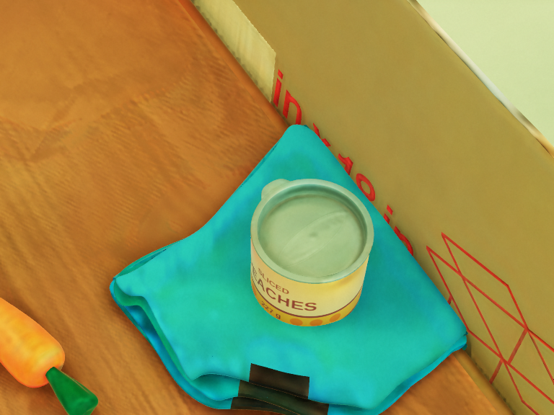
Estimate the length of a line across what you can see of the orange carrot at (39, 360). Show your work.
Physical size ~ 2.8 cm
Opposite edges: (19, 381), (58, 342)
Size in the image = sqrt((58 - 19)**2 + (381 - 342)**2) = 55 px
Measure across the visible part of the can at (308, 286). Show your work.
Physical size ~ 5.9 cm
Opposite edges: (251, 278), (360, 294)
Size in the image = sqrt((360 - 251)**2 + (294 - 278)**2) = 110 px
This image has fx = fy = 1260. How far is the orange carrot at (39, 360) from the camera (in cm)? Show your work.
Distance = focal length * physical size / size in the image = 1260 * 2.8 / 55 = 64.1 cm
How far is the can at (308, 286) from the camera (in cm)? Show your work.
Distance = focal length * physical size / size in the image = 1260 * 5.9 / 110 = 67.6 cm
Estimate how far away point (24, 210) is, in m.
0.737
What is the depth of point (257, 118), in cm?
77.8
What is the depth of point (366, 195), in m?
0.734
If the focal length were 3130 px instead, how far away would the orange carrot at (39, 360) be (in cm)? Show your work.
Distance = focal length * physical size / size in the image = 3130 * 2.8 / 55 = 159.3 cm
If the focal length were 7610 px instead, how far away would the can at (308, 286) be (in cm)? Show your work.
Distance = focal length * physical size / size in the image = 7610 * 5.9 / 110 = 408.2 cm
